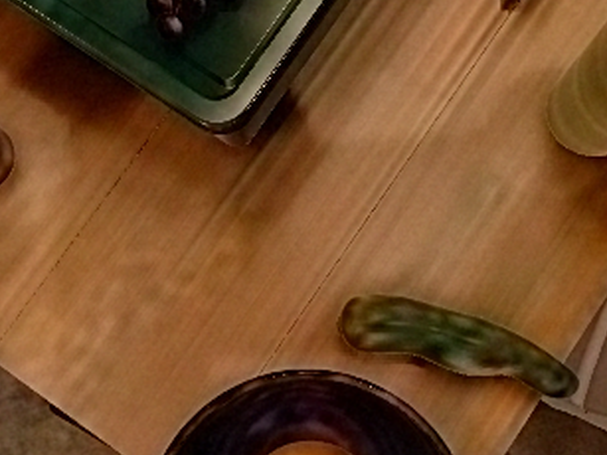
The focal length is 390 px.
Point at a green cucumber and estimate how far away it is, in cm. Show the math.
Position in the image: (467, 347)
Edge pixels: (340, 314), (569, 369)
Apparent span = √((569 - 340)² + (369 - 314)²) = 236 px
Actual span ≈ 13.7 cm
Distance = focal length · actual span / apparent span = 390 · 13.7 / 236 = 22.6 cm
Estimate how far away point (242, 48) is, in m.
0.259
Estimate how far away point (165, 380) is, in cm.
24.9
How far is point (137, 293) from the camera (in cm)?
25.3
